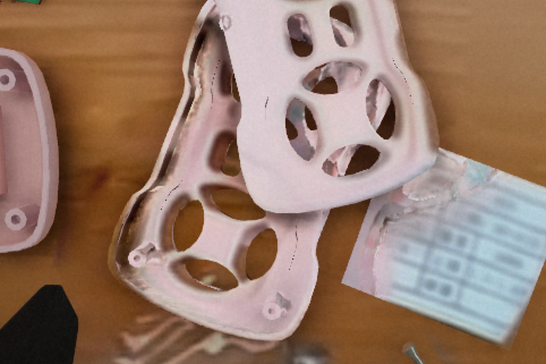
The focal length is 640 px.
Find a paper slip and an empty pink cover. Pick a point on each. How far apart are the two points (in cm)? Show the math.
Paper slip: at (487, 255), depth ~ 17.8 cm
Empty pink cover: at (272, 310), depth ~ 17.3 cm
Offset across the image ~ 6.1 cm
Depth offset = 17.8 - 17.3 = 0.5 cm
Total distance = sqrt(offset across the image**2 + depth offset**2) = sqrt(6.1**2 + 0.5**2) = 6.1 cm
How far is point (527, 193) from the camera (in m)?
0.18
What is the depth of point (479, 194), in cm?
17.6
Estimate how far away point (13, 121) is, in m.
0.18
